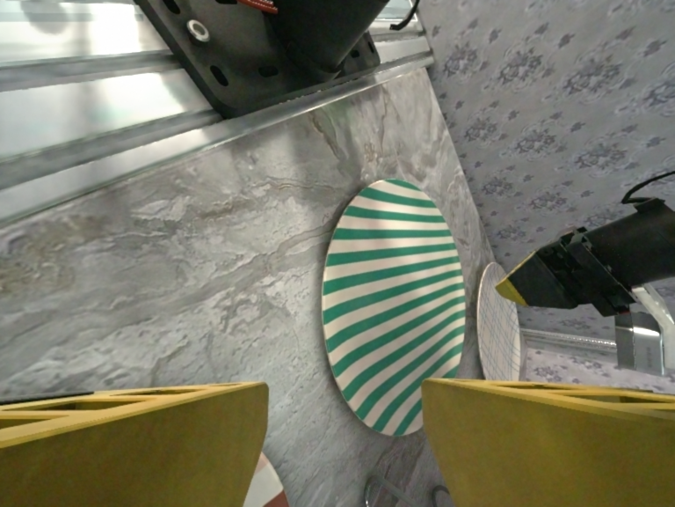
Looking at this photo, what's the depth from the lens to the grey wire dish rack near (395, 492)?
Approx. 14.3 centimetres

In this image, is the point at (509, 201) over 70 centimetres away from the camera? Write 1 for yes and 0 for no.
0

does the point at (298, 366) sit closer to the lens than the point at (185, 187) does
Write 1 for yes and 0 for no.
0

